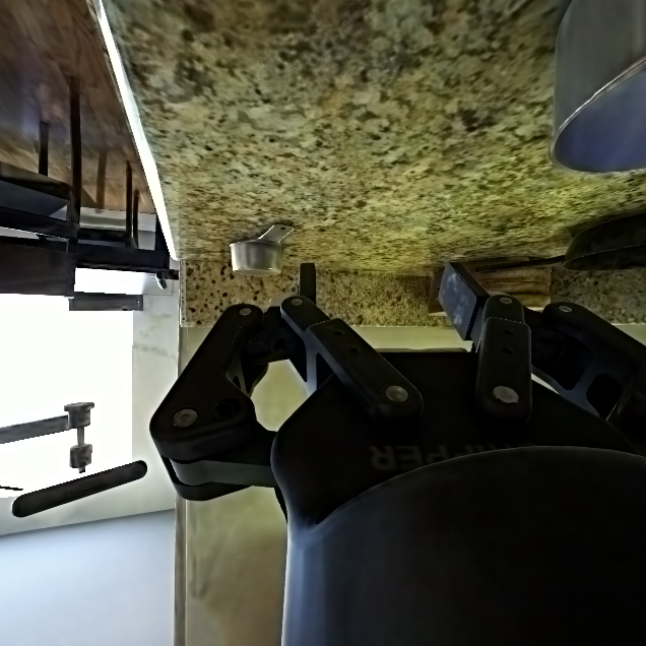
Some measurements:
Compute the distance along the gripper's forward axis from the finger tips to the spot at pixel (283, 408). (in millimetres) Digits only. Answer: 238
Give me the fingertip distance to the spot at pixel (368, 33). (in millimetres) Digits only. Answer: 99
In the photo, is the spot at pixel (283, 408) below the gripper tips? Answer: Yep
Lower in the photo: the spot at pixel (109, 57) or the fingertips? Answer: The fingertips
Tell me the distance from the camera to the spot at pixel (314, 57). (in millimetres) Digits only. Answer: 143
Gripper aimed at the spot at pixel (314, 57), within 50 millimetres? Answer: Nope
